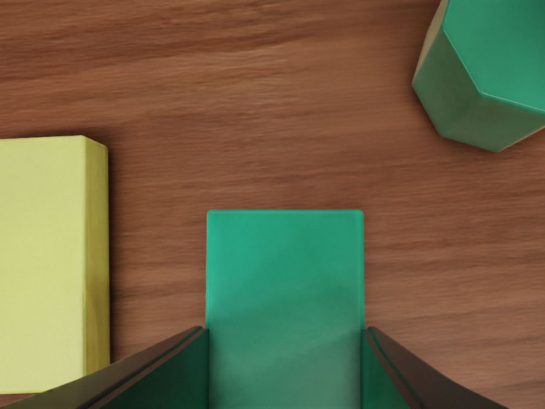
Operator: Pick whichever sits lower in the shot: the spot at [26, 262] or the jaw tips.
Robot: The jaw tips
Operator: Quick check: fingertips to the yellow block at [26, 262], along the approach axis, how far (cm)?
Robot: Approx. 3.2 centimetres
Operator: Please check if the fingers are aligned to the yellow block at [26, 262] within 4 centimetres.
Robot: No
